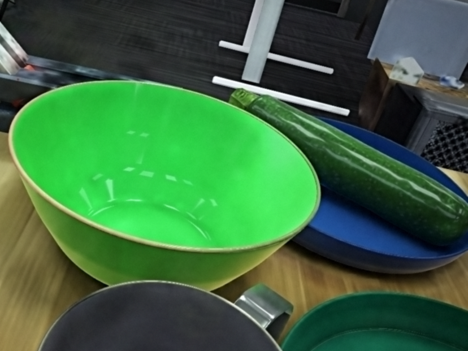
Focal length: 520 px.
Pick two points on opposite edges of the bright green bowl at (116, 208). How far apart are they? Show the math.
Actual size ≈ 14.7 cm
Edges: (20, 177), (320, 194)
Apparent size = √((320 - 20)² + (194 - 177)²) = 300 px
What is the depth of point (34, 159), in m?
0.273
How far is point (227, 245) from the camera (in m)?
0.305
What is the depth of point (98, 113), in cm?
31.8
